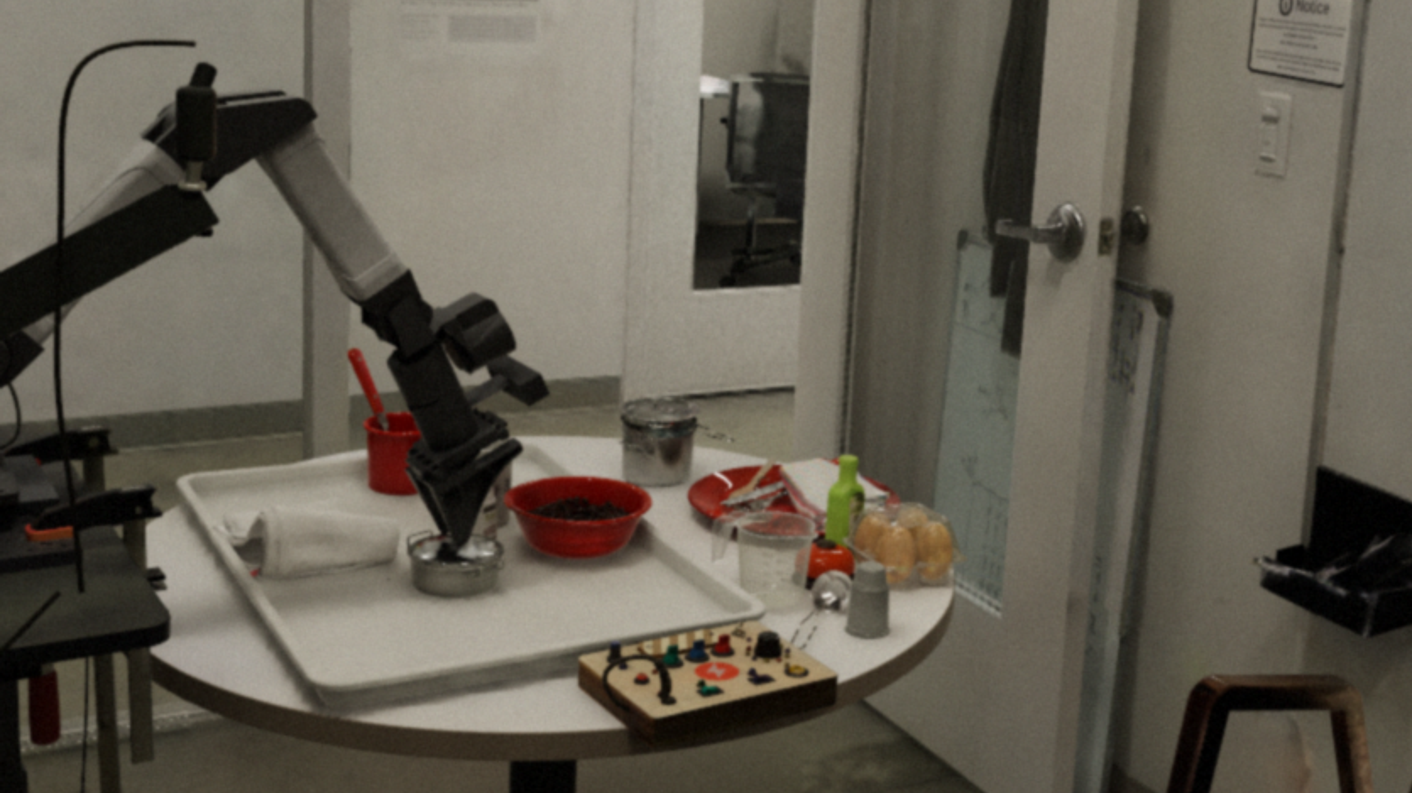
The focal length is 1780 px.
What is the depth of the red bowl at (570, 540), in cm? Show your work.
Physical span ≈ 13.5 cm
Opposite edges: (516, 518), (640, 518)
Apparent span = 640 - 516 = 124 px
Depth = focal length × physical span / apparent span = 1780 × 13.5 / 124 = 193.8 cm
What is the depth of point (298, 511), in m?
1.85
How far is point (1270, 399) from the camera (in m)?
2.59
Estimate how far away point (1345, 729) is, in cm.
211.5
